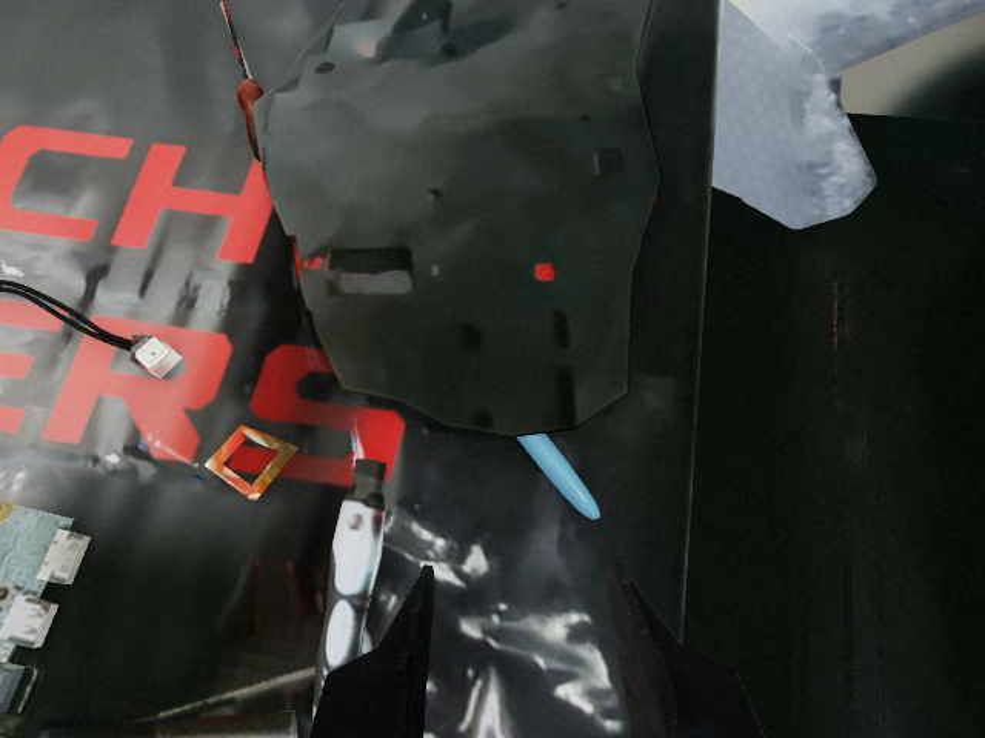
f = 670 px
To aim straight at the red handled screwdriver at (245,88), how far up or down in the end effector's frame should the gripper travel?
Target offset 9.1 cm up.

What's the planar correction from the current tool axis to the point at (757,149)?
Approximately 13.4 cm right and 6.3 cm up.

What 3D move, in the hand's own frame, puts the fingertips on the point at (611,302)?
Approximately 3.9 cm right, 1.6 cm up and 13.5 cm forward.

Does the red handled screwdriver at (245,88) sit on the left-hand side of the gripper in this picture?
Yep.

what sideways move puts the gripper in line with the light blue handle at (560,475)?
1.7 cm right, more or less.

How much more must the gripper move forward for its fingers to be level with the red handled screwdriver at (245,88)?
The red handled screwdriver at (245,88): 19.8 cm.

how do i move the hand so it points straight at the point at (619,71), left/right and up/down
You'd go 5.0 cm right and 9.8 cm up.

How much reach is still needed along the approach axis to get level with the light blue handle at (560,475)?
Roughly 8.9 cm ahead of the tips.

